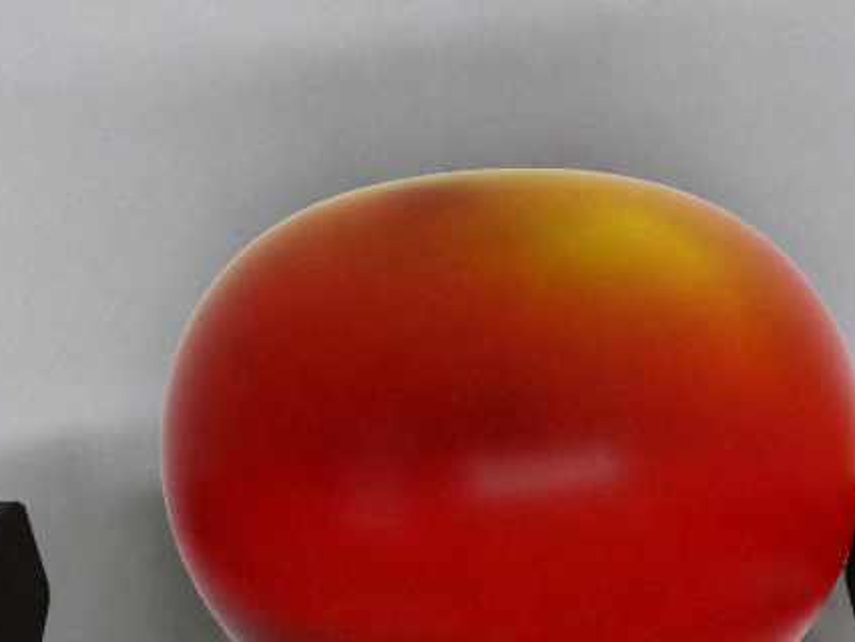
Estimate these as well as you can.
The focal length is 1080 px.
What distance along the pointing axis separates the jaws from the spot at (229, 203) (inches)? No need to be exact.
2in

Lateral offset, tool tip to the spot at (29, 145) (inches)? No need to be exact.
2in left

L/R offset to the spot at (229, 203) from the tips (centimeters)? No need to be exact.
3cm left

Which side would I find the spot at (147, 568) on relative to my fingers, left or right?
left

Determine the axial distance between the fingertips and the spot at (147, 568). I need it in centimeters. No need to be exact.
3cm

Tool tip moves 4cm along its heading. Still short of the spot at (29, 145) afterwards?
yes

